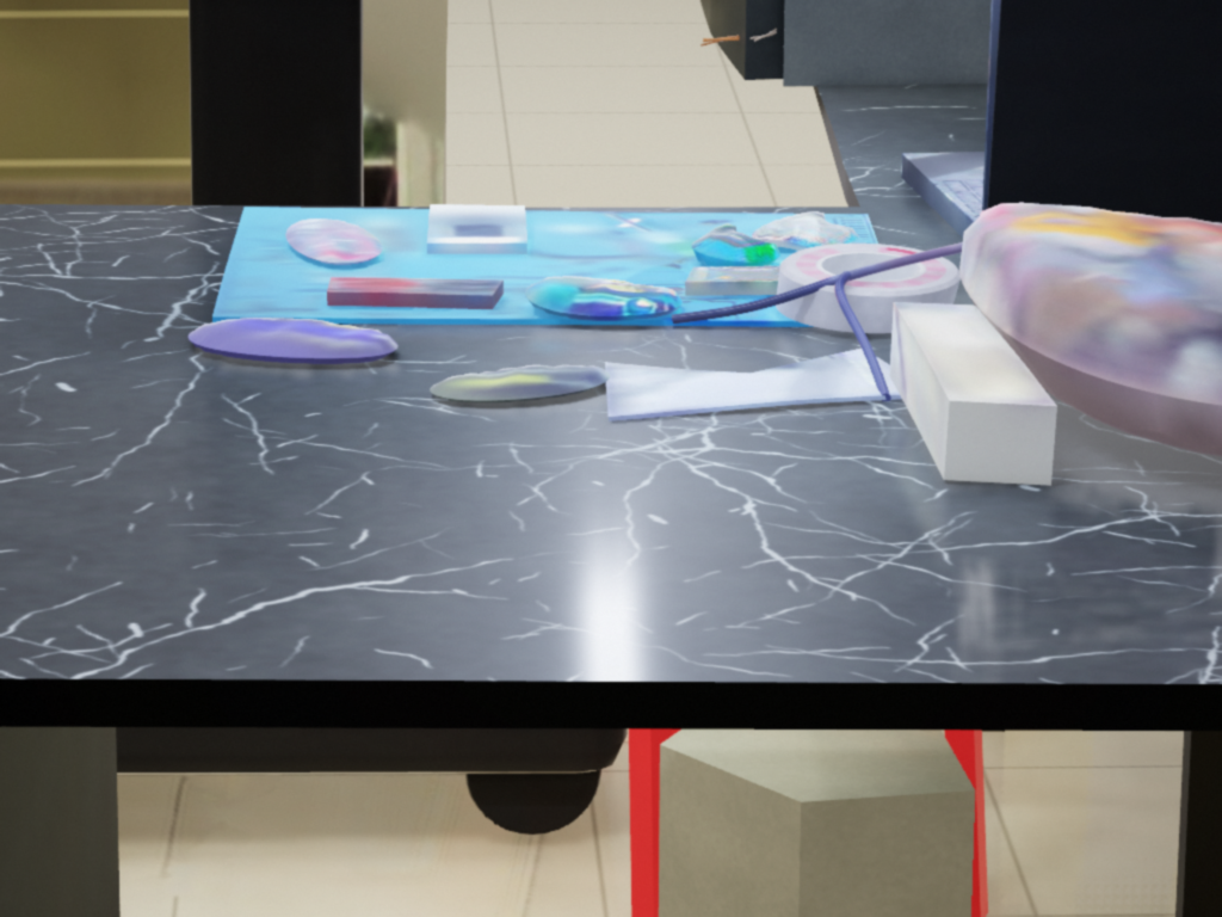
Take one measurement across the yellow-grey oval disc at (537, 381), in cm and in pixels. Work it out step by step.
Physical size ~ 11.9 cm
Endpoints: (431, 392), (609, 374)
Size in the image = sqrt((609 - 431)**2 + (392 - 374)**2) = 179 px
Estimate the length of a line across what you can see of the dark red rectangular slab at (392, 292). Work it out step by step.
Physical size ~ 12.2 cm
Endpoints: (327, 291), (503, 294)
Size in the image = sqrt((503 - 327)**2 + (294 - 291)**2) = 176 px
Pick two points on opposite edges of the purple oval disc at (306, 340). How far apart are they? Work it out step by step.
Physical size ~ 14.0 cm
Endpoints: (188, 337), (397, 344)
Size in the image = sqrt((397 - 188)**2 + (344 - 337)**2) = 209 px
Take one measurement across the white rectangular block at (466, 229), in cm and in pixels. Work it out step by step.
Physical size ~ 7.1 cm
Endpoints: (428, 229), (526, 229)
Size in the image = 526 - 428 = 98 px
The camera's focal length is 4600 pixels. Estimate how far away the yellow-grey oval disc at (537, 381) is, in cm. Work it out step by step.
Depth = focal length * physical size / size in the image = 4600 * 11.9 / 179 = 305.8 cm
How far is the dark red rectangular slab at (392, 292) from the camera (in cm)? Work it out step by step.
Depth = focal length * physical size / size in the image = 4600 * 12.2 / 176 = 318.9 cm
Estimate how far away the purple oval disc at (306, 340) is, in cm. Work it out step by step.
Depth = focal length * physical size / size in the image = 4600 * 14.0 / 209 = 308.1 cm
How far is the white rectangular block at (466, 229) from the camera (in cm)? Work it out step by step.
Depth = focal length * physical size / size in the image = 4600 * 7.1 / 98 = 333.3 cm
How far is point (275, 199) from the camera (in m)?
4.433
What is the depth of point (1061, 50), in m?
3.275
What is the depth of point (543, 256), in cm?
329.7
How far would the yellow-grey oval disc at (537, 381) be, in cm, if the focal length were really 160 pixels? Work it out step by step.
Depth = focal length * physical size / size in the image = 160 * 11.9 / 179 = 10.6 cm
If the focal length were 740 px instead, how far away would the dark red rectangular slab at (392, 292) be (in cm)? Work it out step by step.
Depth = focal length * physical size / size in the image = 740 * 12.2 / 176 = 51.3 cm
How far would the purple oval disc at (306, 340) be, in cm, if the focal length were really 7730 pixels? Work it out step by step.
Depth = focal length * physical size / size in the image = 7730 * 14.0 / 209 = 517.8 cm
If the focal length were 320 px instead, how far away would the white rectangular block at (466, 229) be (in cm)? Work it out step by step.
Depth = focal length * physical size / size in the image = 320 * 7.1 / 98 = 23.2 cm
